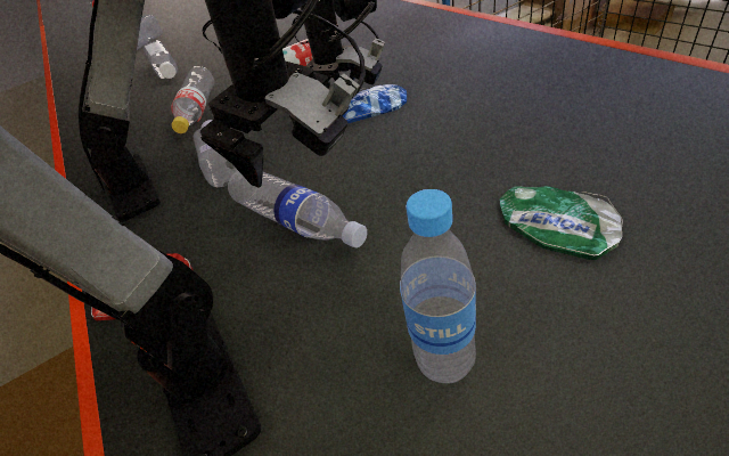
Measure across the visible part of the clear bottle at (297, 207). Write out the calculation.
Real size ≈ 5.8 cm
Edge pixels: (288, 227), (307, 189)
Apparent size = √((307 − 288)² + (227 − 189)²) = 42 px
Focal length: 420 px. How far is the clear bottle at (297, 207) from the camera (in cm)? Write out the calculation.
Distance = focal length × real size / apparent size = 420 × 5.8 / 42 = 58.0 cm
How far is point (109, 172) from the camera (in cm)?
70.2
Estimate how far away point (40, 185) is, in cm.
26.3
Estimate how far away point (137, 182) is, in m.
0.732
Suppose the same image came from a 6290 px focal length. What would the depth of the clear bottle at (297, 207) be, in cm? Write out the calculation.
Distance = focal length × real size / apparent size = 6290 × 5.8 / 42 = 868.6 cm
